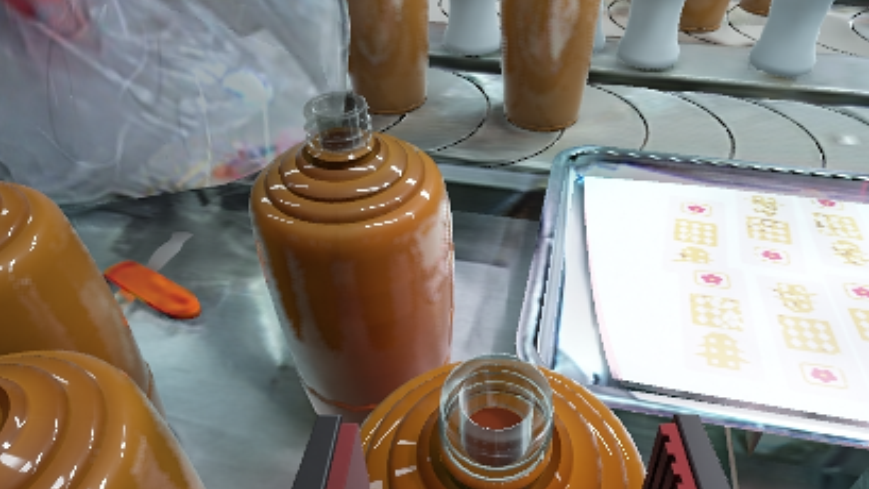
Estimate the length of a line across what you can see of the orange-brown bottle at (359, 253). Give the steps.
Physical span: about 8.3 cm
Edge pixels: (268, 284), (452, 223)
Span in the image = sqrt((452 - 268)^2 + (284 - 223)^2) = 194 px
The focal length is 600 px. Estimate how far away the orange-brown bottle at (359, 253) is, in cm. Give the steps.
Depth = focal length * physical span / span in the image = 600 * 8.3 / 194 = 25.7 cm
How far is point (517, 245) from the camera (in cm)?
47.1
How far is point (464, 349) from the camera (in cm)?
39.1
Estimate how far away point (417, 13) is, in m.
0.535
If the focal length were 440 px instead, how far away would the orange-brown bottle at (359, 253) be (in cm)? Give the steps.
Depth = focal length * physical span / span in the image = 440 * 8.3 / 194 = 18.8 cm
